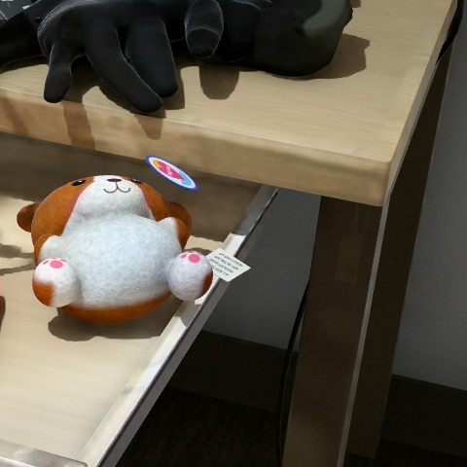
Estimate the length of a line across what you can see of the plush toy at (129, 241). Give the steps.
Real size ≈ 8.4 cm
Endpoints: (108, 175), (152, 311)
Size in the image = √((152 − 108)² + (311 − 175)²) = 143 px
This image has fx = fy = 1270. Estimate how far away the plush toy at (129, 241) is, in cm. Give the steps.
Depth = focal length × real size ÷ size in the image = 1270 × 8.4 ÷ 143 = 74.6 cm
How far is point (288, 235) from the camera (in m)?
1.708
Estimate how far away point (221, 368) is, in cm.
182.7
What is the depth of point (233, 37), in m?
0.857
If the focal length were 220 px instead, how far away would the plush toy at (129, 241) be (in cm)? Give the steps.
Depth = focal length × real size ÷ size in the image = 220 × 8.4 ÷ 143 = 12.9 cm
